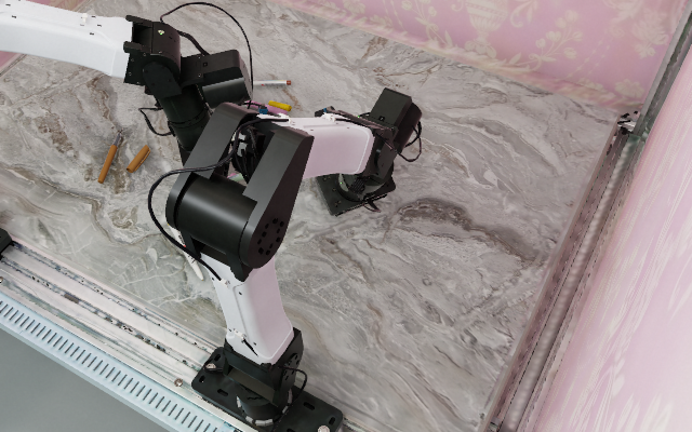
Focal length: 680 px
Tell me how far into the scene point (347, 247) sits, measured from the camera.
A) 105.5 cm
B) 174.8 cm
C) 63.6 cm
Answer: A
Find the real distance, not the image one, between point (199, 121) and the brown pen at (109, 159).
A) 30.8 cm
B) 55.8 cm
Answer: A
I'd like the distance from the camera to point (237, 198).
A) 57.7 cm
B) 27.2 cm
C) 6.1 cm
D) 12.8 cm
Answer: A
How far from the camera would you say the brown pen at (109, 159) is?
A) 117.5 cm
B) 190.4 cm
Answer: A
